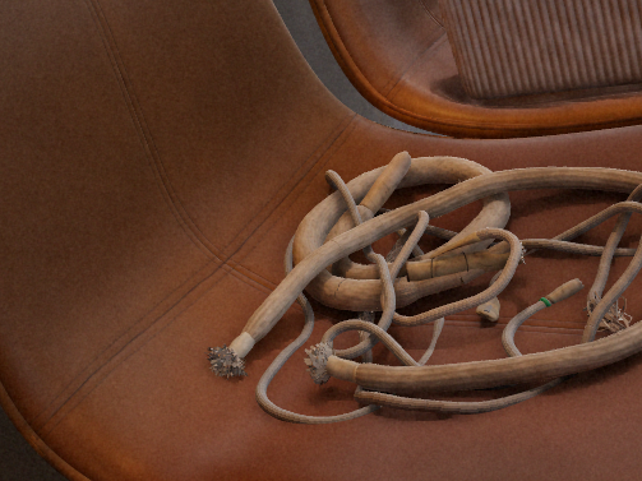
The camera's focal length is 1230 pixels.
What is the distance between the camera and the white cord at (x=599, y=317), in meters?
Approx. 0.681 m.

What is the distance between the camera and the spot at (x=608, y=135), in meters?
Approx. 0.859 m.

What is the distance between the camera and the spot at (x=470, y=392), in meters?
Approx. 0.665 m.

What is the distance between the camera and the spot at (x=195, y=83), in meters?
Approx. 0.823 m.

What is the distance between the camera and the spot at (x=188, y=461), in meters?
Approx. 0.633 m.

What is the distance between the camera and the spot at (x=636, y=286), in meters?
Approx. 0.732 m.

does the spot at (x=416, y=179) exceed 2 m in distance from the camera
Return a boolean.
False

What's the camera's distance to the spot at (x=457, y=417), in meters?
Approx. 0.642 m.

